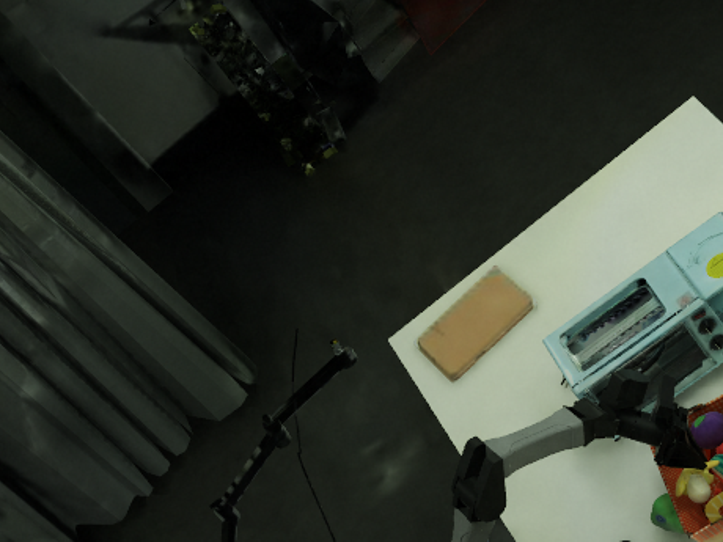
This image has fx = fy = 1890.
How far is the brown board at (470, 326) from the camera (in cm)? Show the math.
Real size ≈ 26.7 cm
Edge pixels: (432, 363), (517, 283)
Apparent size = √((517 − 432)² + (363 − 283)²) = 117 px
Distance from the camera = focal length × real size ÷ apparent size = 1890 × 26.7 ÷ 117 = 431.3 cm
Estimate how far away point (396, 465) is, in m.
5.264
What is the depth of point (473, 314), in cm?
430.5
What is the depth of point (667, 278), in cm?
378.0
